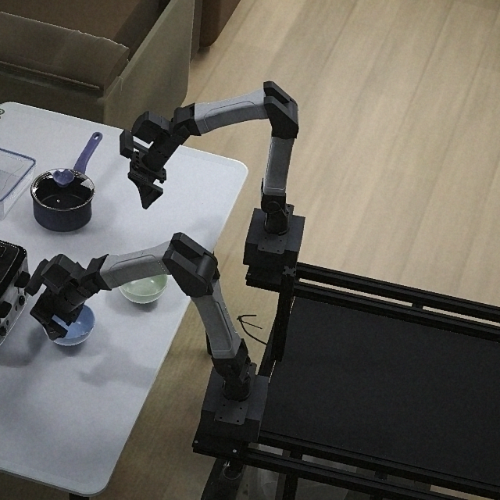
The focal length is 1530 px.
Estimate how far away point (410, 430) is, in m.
3.745
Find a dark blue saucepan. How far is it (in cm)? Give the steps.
Pixel: (67, 222)
Opposite edges: (32, 207), (90, 219)
Span in the image = √((90 − 32)² + (219 − 207)²) = 59 px
True span ≈ 15.5 cm
Distance = focal length × true span / span in the image = 1530 × 15.5 / 59 = 401.9 cm
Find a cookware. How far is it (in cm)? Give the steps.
Pixel: (69, 183)
Opposite edges: (31, 189), (95, 189)
Span in the image = 95 − 31 = 64 px
True span ≈ 16.8 cm
Distance = focal length × true span / span in the image = 1530 × 16.8 / 64 = 401.6 cm
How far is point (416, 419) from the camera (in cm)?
377.1
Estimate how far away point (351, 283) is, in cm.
407.5
